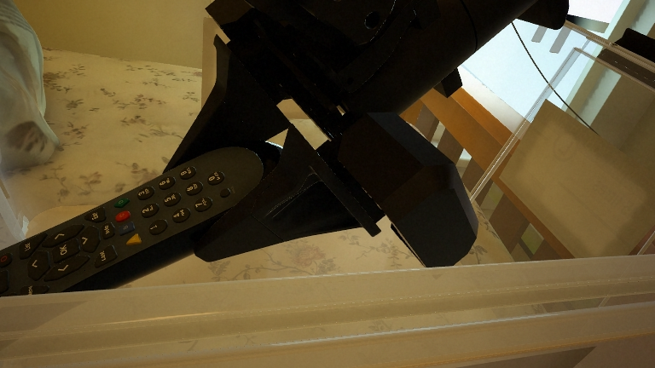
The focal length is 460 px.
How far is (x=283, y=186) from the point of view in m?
0.182

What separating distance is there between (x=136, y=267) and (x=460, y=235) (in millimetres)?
135

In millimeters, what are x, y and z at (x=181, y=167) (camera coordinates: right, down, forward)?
(-73, -8, 229)

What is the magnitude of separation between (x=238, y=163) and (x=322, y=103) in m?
0.056

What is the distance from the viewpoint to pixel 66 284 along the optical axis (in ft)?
0.622

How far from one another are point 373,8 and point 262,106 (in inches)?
4.31

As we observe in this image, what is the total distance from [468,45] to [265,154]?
4.19 inches

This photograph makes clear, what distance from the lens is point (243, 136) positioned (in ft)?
0.815

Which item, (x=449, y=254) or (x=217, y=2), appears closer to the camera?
(x=449, y=254)

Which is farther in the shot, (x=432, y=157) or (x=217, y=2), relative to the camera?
(x=217, y=2)

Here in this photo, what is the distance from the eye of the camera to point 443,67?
20.4 cm

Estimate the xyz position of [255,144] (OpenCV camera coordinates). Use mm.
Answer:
(-37, -20, 232)

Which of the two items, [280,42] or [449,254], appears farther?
[280,42]

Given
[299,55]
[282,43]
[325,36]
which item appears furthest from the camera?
[282,43]

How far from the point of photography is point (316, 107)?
0.212 meters

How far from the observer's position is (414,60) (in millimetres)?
194

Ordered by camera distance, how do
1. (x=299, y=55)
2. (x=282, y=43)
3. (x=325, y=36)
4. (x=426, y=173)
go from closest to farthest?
(x=426, y=173)
(x=325, y=36)
(x=299, y=55)
(x=282, y=43)

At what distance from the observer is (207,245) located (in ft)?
0.642

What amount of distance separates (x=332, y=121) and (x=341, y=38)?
40 mm

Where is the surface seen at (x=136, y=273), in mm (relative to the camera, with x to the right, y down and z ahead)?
(-84, 39, 200)

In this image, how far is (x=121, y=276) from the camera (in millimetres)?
196

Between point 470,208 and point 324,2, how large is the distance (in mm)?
86

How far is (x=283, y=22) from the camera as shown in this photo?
0.210 m
